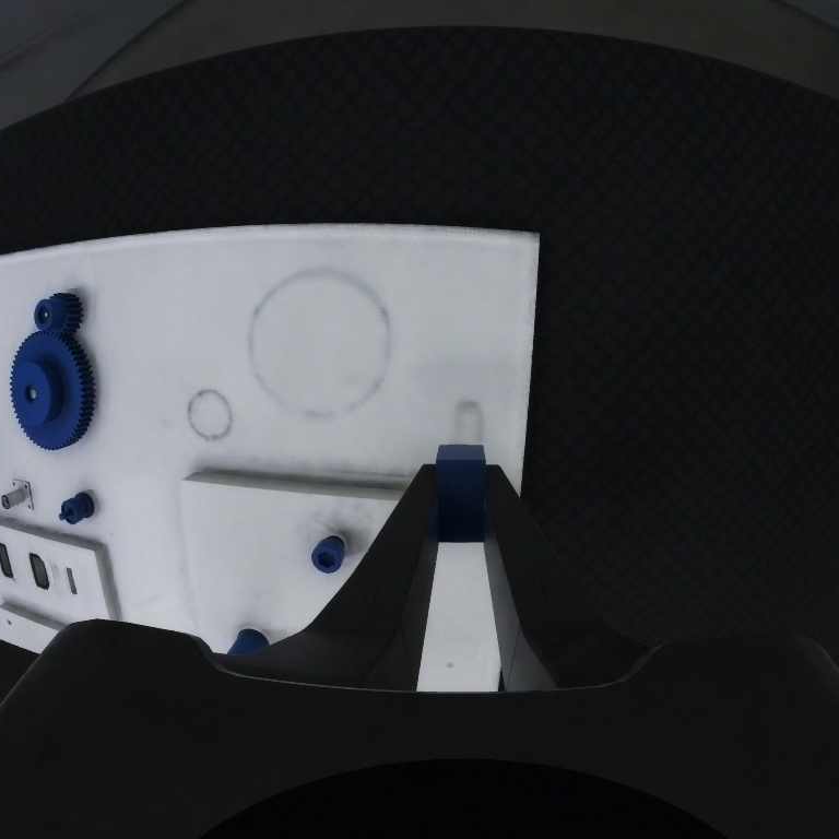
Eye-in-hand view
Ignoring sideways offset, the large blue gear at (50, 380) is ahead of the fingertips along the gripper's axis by 0.06 m.
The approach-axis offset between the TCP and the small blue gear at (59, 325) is 0.08 m.
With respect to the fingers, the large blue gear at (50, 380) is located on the left.
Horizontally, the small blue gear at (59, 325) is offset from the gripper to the left.
